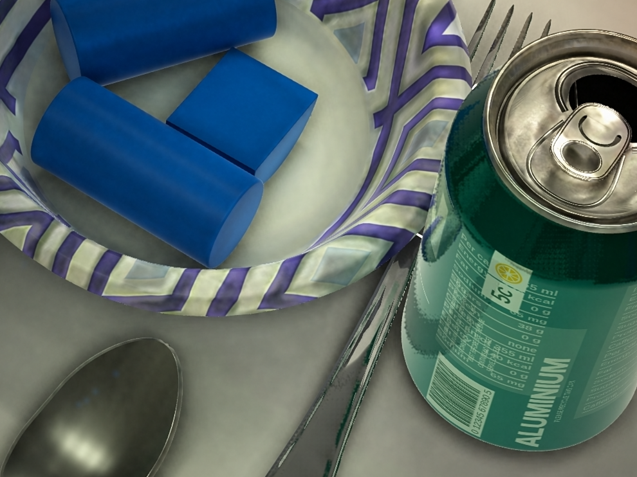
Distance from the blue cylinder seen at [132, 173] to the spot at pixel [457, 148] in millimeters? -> approx 115 millimetres
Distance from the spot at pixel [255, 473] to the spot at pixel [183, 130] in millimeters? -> approx 98 millimetres
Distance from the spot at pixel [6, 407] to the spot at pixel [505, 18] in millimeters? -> approx 184 millimetres
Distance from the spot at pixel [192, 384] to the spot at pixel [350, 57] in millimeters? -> approx 113 millimetres
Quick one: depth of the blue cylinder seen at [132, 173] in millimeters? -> Roughly 602 millimetres.
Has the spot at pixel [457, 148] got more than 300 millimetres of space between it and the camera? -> yep
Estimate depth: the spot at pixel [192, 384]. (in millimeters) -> It's about 607 millimetres away.
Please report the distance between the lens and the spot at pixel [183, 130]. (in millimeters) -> Around 617 millimetres.
